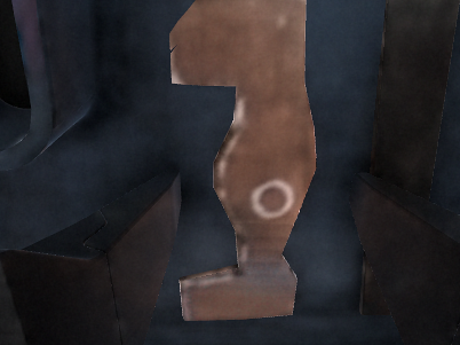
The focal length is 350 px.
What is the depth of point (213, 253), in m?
0.120
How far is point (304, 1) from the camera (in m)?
0.091
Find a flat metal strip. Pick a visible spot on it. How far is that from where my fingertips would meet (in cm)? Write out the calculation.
Where the fingertips would meet: pixel (265, 187), depth ≈ 11.1 cm
Flat metal strip: pixel (415, 127), depth ≈ 10.4 cm
Forward = object depth - fingertip depth = 10.4 - 11.1 = -0.7 cm
Right of the fingertips ≈ 4.4 cm
Down from the fingertips ≈ -1.8 cm
Distance = √(forward² + right² + down²) = √((-0.7)² + 4.4² + (-1.8)²) = 4.8 cm
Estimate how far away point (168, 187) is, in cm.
9.3
